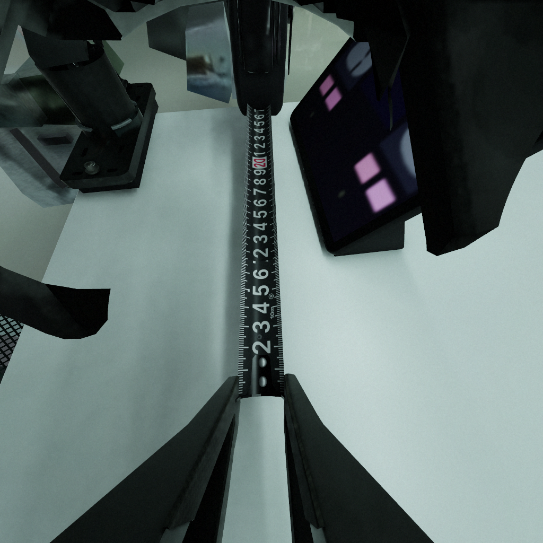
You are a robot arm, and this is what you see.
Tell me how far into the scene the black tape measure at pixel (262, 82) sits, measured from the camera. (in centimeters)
16.5 cm.
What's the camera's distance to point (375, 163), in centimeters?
16.2 cm.
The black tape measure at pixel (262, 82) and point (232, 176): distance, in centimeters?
9.2 cm.
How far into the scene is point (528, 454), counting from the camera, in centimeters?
12.4 cm.
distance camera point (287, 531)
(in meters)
0.111 m.
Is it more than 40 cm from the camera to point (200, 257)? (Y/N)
N.
